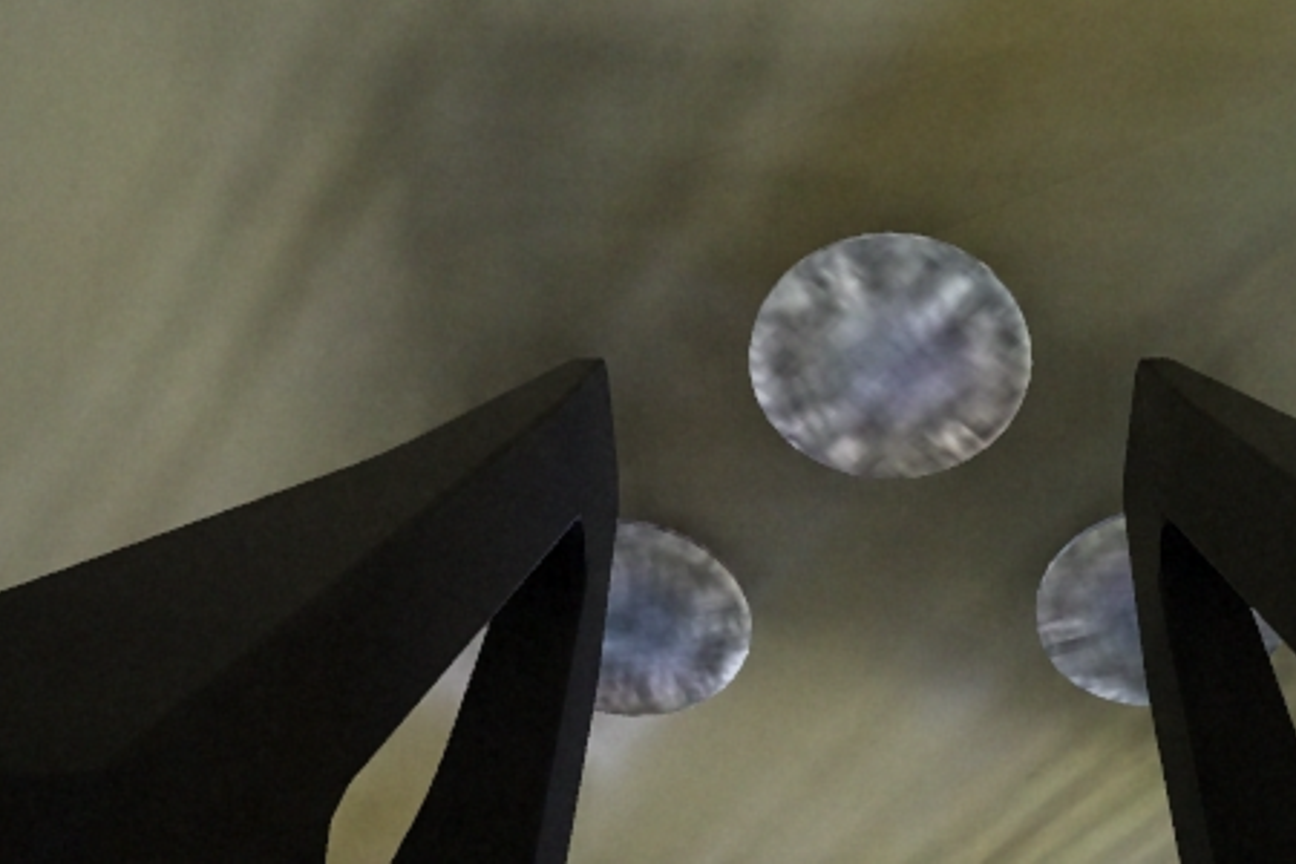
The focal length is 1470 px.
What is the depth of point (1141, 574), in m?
0.117
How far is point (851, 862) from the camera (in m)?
0.170
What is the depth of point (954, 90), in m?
0.120
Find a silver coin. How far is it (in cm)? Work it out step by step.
Pixel: (871, 381)
Edge pixels: (748, 355), (1030, 355)
Size in pixels = 1030 - 748 = 282 px
True size ~ 2.5 cm
Depth = focal length * true size / size in pixels = 1470 * 2.5 / 282 = 13.0 cm
